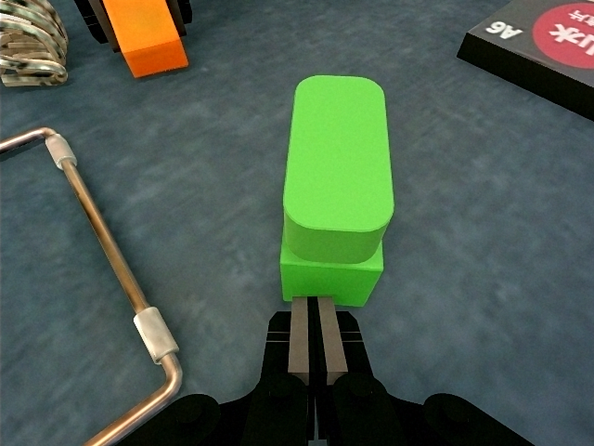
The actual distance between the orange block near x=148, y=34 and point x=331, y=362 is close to 0.191 meters.
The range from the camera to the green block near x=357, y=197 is 0.090 meters.
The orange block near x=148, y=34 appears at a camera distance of 0.185 meters.
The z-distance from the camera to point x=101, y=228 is 0.142 meters.
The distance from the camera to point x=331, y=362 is 0.085 meters.
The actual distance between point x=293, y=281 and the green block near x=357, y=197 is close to 0.039 meters.
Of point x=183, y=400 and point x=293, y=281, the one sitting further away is point x=293, y=281.
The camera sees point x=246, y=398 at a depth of 0.079 meters.
